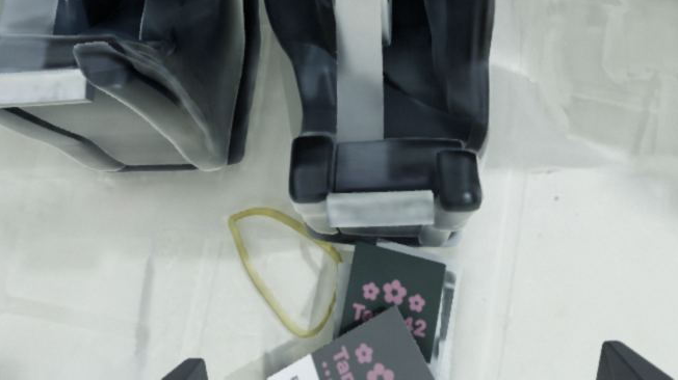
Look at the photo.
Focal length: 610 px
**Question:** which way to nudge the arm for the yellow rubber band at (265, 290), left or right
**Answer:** left

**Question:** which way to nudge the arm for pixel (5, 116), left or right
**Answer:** left

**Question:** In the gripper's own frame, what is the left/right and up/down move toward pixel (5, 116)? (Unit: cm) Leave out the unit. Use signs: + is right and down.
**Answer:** -11.5, -1.7

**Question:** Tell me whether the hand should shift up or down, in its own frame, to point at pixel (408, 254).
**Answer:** down

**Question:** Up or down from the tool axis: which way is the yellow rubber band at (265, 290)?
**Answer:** down

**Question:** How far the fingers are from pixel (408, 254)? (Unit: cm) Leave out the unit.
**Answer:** 14.2

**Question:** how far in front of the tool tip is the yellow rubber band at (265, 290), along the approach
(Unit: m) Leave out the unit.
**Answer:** 0.127

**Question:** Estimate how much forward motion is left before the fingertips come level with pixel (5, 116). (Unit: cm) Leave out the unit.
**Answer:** 8.3

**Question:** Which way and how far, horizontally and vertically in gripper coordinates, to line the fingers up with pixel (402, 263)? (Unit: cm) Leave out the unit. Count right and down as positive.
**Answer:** 0.2, 6.5

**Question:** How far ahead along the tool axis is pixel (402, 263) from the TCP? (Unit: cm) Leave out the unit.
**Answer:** 12.6

